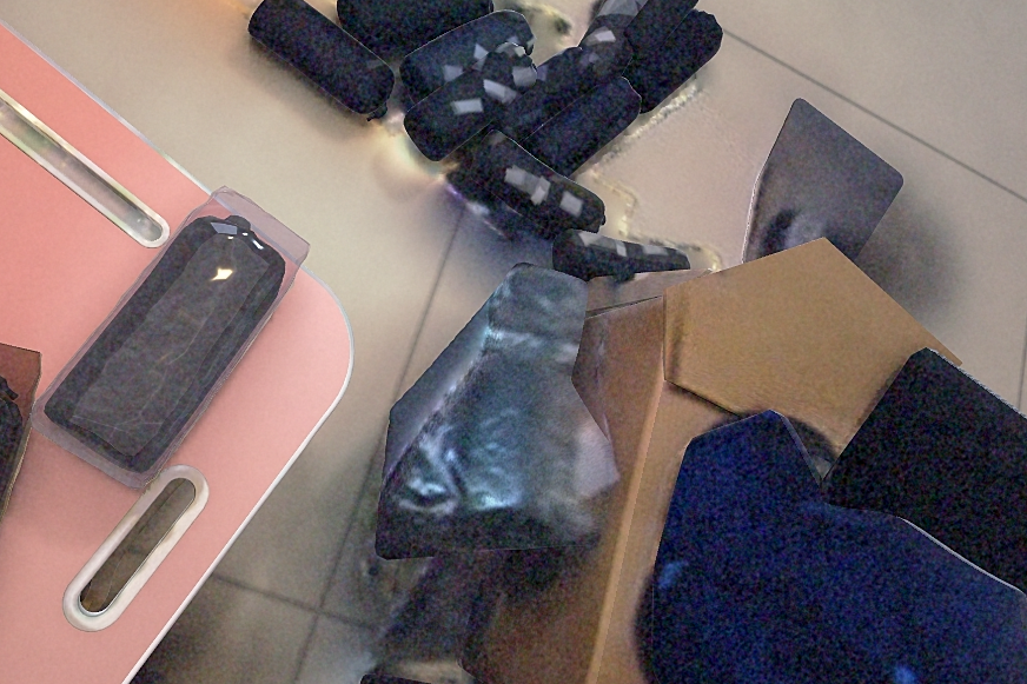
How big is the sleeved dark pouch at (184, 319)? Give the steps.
Physical size ≈ 17.8 cm
Edge pixels: (81, 457), (266, 211)
Size in the image = √((266 − 81)² + (457 − 211)²) = 308 px
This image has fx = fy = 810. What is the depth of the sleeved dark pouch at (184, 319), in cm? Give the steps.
Distance = focal length × physical size ÷ size in the image = 810 × 17.8 ÷ 308 = 46.8 cm
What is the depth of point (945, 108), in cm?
114.4
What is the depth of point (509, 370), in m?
0.690
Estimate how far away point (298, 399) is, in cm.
53.2
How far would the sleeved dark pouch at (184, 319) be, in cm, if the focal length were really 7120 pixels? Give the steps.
Distance = focal length × physical size ÷ size in the image = 7120 × 17.8 ÷ 308 = 411.5 cm
